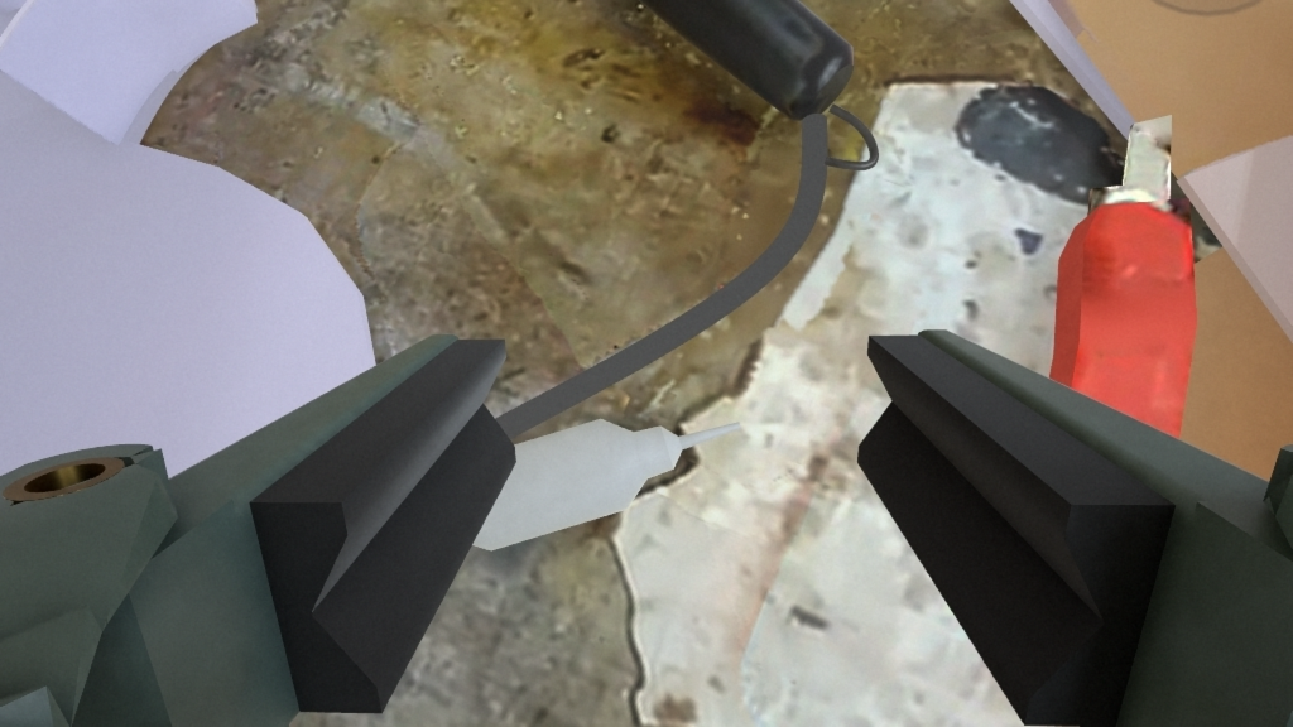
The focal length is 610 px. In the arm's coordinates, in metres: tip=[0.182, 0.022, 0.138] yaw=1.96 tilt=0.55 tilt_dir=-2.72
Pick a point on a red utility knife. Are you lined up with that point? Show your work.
Red utility knife: pixel (1116, 282)
Where the gripper would land: (684, 442)
Gap right in the picture ≈ 0.124 m
Gap up in the picture ≈ 0.045 m
Picture right, in the arm's axes = (cos(yaw), sin(yaw)) = (cos(1.96), sin(1.96)) = (-0.379, 0.925)
Picture up, in the arm's axes = (-sin(yaw), cos(yaw)) = (-0.925, -0.379)
Move = gap right × picture right + gap up × picture up = 0.124 × (-0.379, 0.925) + 0.045 × (-0.925, -0.379) = (-0.089, 0.098) m
Goal = tip + move = (0.182, 0.022) + (-0.089, 0.098) = (0.093, 0.120) m
Distance to move = √((-0.089)² + 0.098²) = 0.132 m
Lined up (within 0.02 m)? 0.132 ≥ 0.02, so no
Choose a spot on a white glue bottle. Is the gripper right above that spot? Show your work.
White glue bottle: pixel (592, 455)
Where the gripper would land: (684, 442)
Gap right in the picture ≈ -0.025 m
Gap up in the picture ≈ -0.005 m
Picture right, in the arm's axes = (cos(yaw), sin(yaw)) = (cos(1.96), sin(1.96)) = (-0.379, 0.925)
Picture up, in the arm's axes = (-sin(yaw), cos(yaw)) = (-0.925, -0.379)
Move = gap right × picture right + gap up × picture up = -0.025 × (-0.379, 0.925) + (-0.005) × (-0.925, -0.379) = (0.014, -0.021) m
Goal = tip + move = (0.182, 0.022) + (0.014, -0.021) = (0.196, 0.001) m
Distance to move = √(0.014² + (-0.021)²) = 0.025 m
Lined up (within 0.02 m)? 0.025 ≥ 0.02, so no
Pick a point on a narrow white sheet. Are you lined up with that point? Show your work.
Narrow white sheet: pixel (1110, 105)
Where the gripper would land: (684, 442)
Gap right in the picture ≈ 0.142 m
Gap up in the picture ≈ 0.112 m
Picture right, in the arm's axes = (cos(yaw), sin(yaw)) = (cos(1.96), sin(1.96)) = (-0.379, 0.925)
Picture up, in the arm's axes = (-sin(yaw), cos(yaw)) = (-0.925, -0.379)
Move = gap right × picture right + gap up × picture up = 0.142 × (-0.379, 0.925) + 0.112 × (-0.925, -0.379) = (-0.157, 0.089) m
Goal = tip + move = (0.182, 0.022) + (-0.157, 0.089) = (0.025, 0.111) m
Distance to move = √((-0.157)² + 0.089²) = 0.180 m
Lined up (within 0.02 m)? 0.180 ≥ 0.02, so no
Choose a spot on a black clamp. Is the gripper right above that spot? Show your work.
Black clamp: pixel (762, 44)
Where the gripper would land: (684, 442)
Gap right in the picture ≈ 0.026 m
Gap up in the picture ≈ 0.123 m
Picture right, in the arm's axes = (cos(yaw), sin(yaw)) = (cos(1.96), sin(1.96)) = (-0.379, 0.925)
Picture up, in the arm's axes = (-sin(yaw), cos(yaw)) = (-0.925, -0.379)
Move = gap right × picture right + gap up × picture up = 0.026 × (-0.379, 0.925) + 0.123 × (-0.925, -0.379) = (-0.124, -0.023) m
Goal = tip + move = (0.182, 0.022) + (-0.124, -0.023) = (0.058, -0.001) m
Distance to move = √((-0.124)² + (-0.023)²) = 0.126 m
Lined up (within 0.02 m)? 0.126 ≥ 0.02, so no
